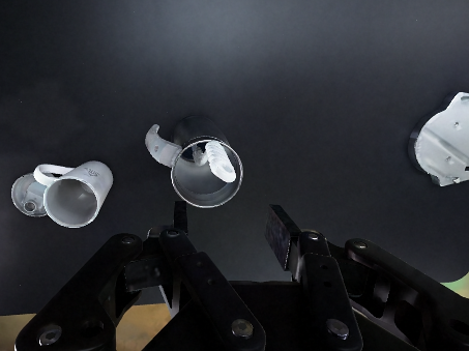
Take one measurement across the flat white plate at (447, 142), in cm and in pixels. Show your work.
Actual span ≈ 17.9 cm
Edge pixels: (467, 93), (467, 180)
Span in pixels = 180 − 93 = 87 px
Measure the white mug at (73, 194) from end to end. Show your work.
Actual span ≈ 10.0 cm
Edge pixels: (43, 197), (108, 192)
Span in pixels = √((108 − 43)² + (197 − 192)²) = 65 px
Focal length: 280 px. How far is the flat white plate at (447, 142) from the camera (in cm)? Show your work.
Distance = focal length × actual span / span in pixels = 280 × 17.9 / 87 = 57.6 cm
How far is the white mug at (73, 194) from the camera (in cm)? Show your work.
Distance = focal length × actual span / span in pixels = 280 × 10.0 / 65 = 43.1 cm
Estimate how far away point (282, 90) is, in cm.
53.6
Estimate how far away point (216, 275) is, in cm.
9.1
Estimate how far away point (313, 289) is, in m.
0.088
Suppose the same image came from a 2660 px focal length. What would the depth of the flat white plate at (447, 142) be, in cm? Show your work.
Distance = focal length × actual span / span in pixels = 2660 × 17.9 / 87 = 547.3 cm
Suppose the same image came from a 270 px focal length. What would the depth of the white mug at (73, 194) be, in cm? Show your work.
Distance = focal length × actual span / span in pixels = 270 × 10.0 / 65 = 41.5 cm
